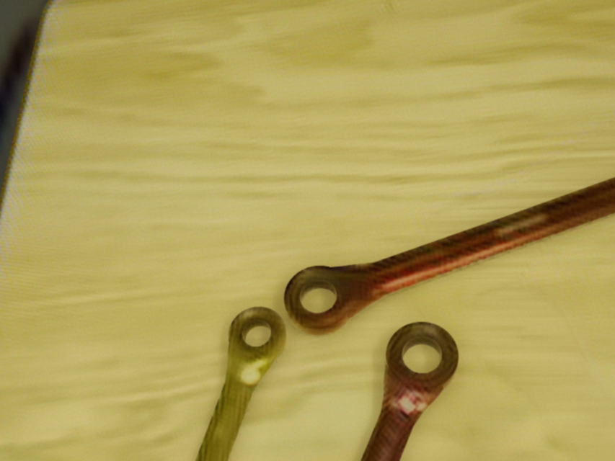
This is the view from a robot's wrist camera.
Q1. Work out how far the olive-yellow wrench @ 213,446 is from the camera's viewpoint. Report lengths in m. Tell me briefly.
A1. Close to 0.324 metres.

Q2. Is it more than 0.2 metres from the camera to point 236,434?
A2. yes

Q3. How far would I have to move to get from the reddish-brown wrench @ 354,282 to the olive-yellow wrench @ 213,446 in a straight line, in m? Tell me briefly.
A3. Best guess: 0.082 metres.

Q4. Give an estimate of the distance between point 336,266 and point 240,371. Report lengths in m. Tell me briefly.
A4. Somewhere around 0.056 metres.

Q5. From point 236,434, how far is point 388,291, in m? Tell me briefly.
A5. Best guess: 0.080 metres.

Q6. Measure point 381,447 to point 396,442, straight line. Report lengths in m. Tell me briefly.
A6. Approximately 0.006 metres.

